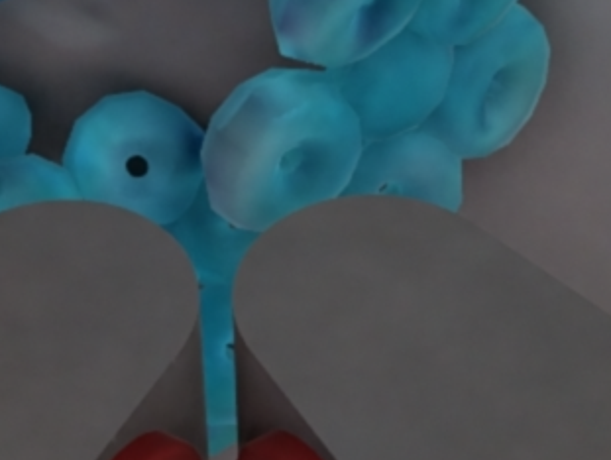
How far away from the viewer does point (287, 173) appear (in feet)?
0.470

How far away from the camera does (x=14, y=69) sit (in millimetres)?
182

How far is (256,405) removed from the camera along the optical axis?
114 millimetres

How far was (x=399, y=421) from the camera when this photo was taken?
0.349 ft

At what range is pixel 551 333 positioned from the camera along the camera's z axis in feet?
0.366

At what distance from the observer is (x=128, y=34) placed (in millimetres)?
173

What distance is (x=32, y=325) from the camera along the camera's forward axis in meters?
0.112

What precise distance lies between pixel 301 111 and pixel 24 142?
2.14 inches

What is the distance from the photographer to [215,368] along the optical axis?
17.2 centimetres

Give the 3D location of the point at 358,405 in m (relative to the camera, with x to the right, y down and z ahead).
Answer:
(0.003, 0.011, 0.107)

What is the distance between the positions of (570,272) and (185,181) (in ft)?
0.133

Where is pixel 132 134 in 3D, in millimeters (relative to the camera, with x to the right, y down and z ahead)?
(-18, -10, 174)

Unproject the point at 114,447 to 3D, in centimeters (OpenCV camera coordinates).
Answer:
(-1.2, 1.3, 10.6)

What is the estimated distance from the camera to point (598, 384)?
10.9 cm
